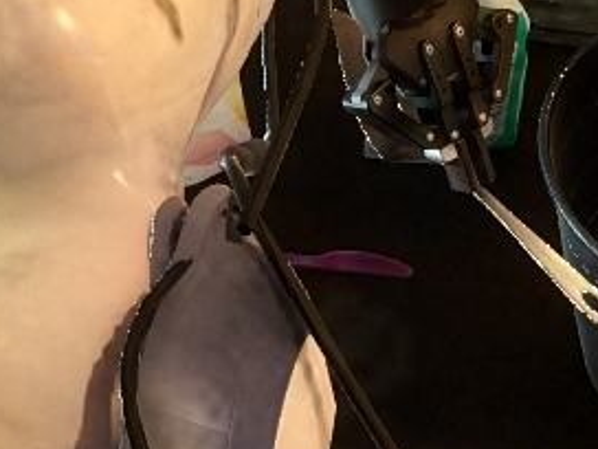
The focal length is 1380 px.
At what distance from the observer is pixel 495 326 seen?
1.168 meters

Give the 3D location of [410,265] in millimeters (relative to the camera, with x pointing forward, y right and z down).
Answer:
(1213, 98, 36)

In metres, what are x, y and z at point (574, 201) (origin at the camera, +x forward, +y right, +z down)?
(1.054, 0.213, -0.018)

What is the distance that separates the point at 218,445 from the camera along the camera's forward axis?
370 millimetres

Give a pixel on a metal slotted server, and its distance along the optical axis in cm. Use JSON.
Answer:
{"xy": [570, 287], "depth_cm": 84.5}

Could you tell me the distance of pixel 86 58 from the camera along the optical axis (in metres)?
0.392

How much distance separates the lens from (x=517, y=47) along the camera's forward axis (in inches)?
46.15

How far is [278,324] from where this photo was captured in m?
0.391

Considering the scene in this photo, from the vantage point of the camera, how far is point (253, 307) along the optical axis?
1.272 feet

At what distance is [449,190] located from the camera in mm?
1261

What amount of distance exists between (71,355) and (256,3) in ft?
0.497

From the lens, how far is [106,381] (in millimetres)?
377

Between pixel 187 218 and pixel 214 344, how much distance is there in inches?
1.48
